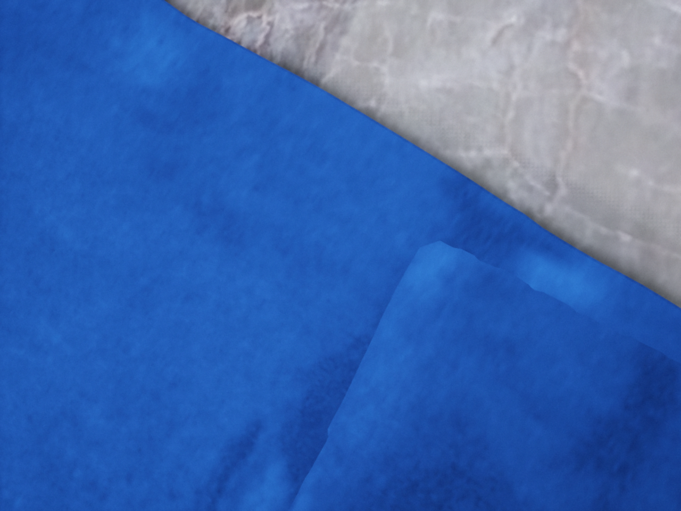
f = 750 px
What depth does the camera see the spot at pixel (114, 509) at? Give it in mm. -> I'd say 146 millimeters.
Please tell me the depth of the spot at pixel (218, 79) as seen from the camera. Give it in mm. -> 153 millimeters, roughly.
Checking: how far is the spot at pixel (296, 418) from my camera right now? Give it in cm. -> The camera is 13.9 centimeters from the spot at pixel (296, 418).
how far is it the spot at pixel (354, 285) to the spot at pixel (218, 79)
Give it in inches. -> About 2.0 inches.
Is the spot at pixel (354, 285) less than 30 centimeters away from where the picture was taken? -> yes
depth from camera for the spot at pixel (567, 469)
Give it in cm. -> About 12.5 centimeters from the camera.
